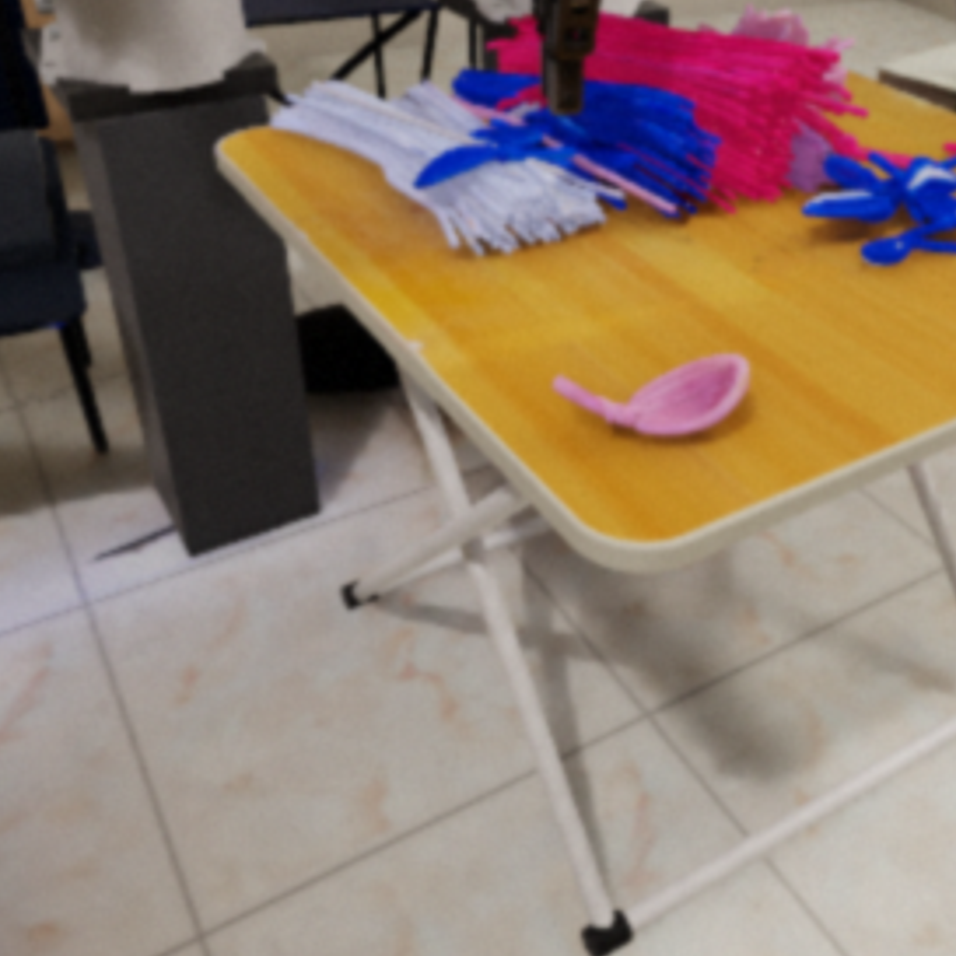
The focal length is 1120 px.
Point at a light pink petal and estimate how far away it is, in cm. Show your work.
Location: (716, 393)
Edge pixels: (584, 409), (748, 387)
Apparent span = √((748 - 584)² + (409 - 387)²) = 165 px
Physical span ≈ 8.2 cm
Distance from the camera = focal length × physical span / apparent span = 1120 × 8.2 / 165 = 55.7 cm
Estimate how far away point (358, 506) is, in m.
1.230
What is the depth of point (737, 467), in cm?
54.3
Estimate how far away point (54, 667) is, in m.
1.023
